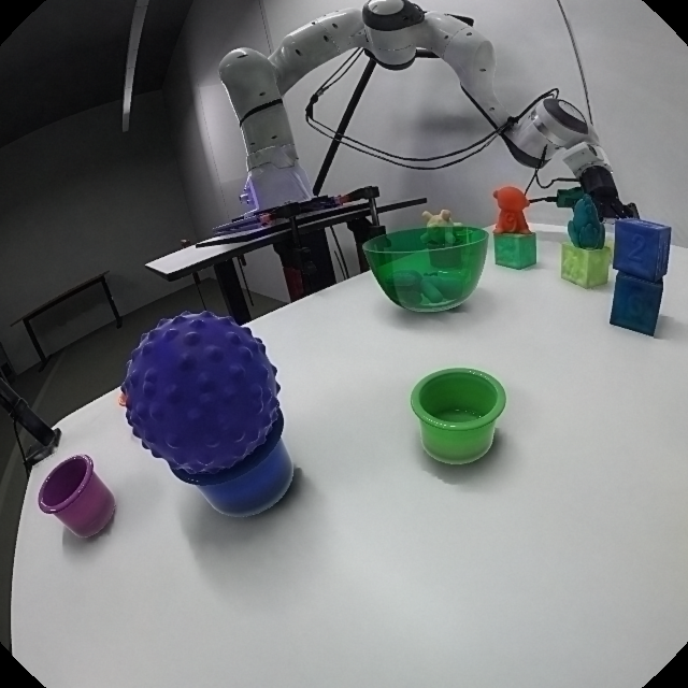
**Question:** Find the distance between the purple ball near (210, 397) and the camera. [mm]
**Answer:** The depth is 117 mm.

**Question:** The lime block near (591, 268) is how far from the camera, in mm?
**Answer:** About 317 mm from the camera.

**Question:** What is the true 3D distance from the green cup near (452, 404) to the point at (484, 331), in mm?
**Answer:** Roughly 129 mm.

**Question:** From this vantage point, how far off is the point at (362, 284), in mm?
**Answer:** It's roughly 500 mm from the lens.

**Question:** What is the distance between the camera and the green cup near (452, 404), in mm?
**Answer:** 198 mm, roughly.

**Question:** Looking at this photo, what's the depth of the purple cup near (74, 482), in mm?
**Answer:** The purple cup near (74, 482) sits about 167 mm away.

**Question:** Hey, which is nearer the camera, the dark blue block near (636, 304) or the point at (621, 189)?
**Answer:** The dark blue block near (636, 304) is the nearer one.

